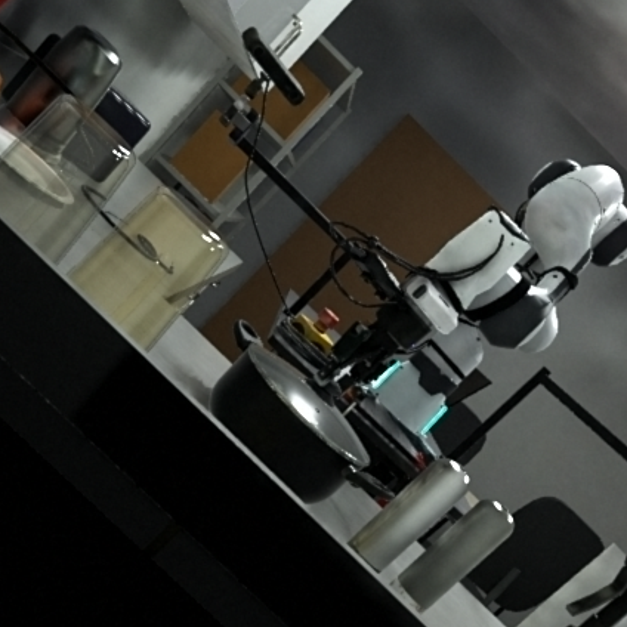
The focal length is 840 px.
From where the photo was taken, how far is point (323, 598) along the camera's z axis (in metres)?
0.807

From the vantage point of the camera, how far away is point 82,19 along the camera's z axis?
6.950 feet

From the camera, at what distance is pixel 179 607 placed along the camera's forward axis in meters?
0.819

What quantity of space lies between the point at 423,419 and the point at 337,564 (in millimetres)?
1050

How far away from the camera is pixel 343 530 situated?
4.158 ft

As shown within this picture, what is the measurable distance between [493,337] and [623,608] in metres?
0.461

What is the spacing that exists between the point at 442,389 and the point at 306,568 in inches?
41.39

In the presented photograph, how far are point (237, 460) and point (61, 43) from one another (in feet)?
3.819

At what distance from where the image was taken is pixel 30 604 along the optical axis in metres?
0.820

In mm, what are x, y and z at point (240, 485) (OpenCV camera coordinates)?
(-71, 167, 796)

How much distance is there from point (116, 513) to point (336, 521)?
1.778 feet

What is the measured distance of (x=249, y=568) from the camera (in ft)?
2.639

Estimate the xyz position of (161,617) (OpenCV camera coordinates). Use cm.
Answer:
(-15.4, 30.9, 82.0)

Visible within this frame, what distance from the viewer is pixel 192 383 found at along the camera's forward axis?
4.117 feet

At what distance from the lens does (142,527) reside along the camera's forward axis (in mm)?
801

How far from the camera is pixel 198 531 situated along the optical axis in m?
0.801

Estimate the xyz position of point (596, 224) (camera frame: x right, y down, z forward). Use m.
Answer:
(0.454, -0.141, 1.400)
